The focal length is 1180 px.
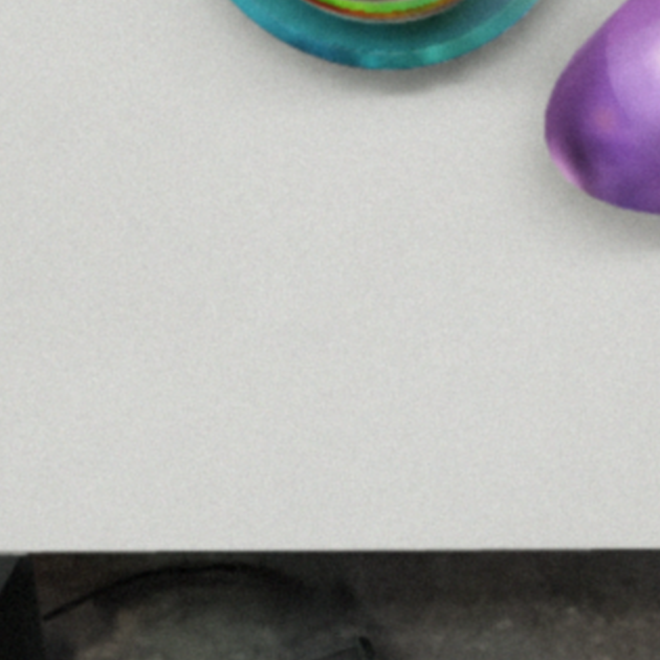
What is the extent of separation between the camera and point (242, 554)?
1187 mm

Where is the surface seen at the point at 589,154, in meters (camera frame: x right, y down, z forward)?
(0.060, -0.040, 0.267)

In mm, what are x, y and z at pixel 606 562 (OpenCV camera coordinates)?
(266, 222, 1146)

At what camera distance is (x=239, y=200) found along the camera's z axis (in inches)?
12.64

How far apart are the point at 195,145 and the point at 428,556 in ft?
2.941

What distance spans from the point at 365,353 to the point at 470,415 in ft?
0.109

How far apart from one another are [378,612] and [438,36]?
0.955m

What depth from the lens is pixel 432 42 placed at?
0.955 feet

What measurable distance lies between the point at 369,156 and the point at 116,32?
0.075 m

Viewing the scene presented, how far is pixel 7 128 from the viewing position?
0.325 m

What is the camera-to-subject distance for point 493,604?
116.7cm

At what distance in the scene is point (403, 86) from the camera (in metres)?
0.310

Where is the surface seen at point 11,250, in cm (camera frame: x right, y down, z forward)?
(-8.6, -2.2, 33.1)

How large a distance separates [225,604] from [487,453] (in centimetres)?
91.3

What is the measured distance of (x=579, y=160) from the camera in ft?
0.890

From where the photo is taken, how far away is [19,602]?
4.86 inches

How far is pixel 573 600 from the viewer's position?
115.7cm
